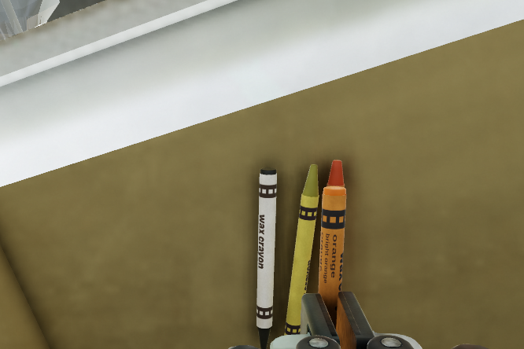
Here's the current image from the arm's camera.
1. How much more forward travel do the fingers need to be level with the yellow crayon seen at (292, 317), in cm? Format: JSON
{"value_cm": 5.6}
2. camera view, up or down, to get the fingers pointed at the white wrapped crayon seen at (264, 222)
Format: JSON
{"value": "up"}
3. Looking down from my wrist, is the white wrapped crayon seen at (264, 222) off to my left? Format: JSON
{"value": true}
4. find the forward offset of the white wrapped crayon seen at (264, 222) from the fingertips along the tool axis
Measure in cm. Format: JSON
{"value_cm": 5.4}
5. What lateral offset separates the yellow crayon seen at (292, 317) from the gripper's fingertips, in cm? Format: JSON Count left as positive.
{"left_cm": 0.7}
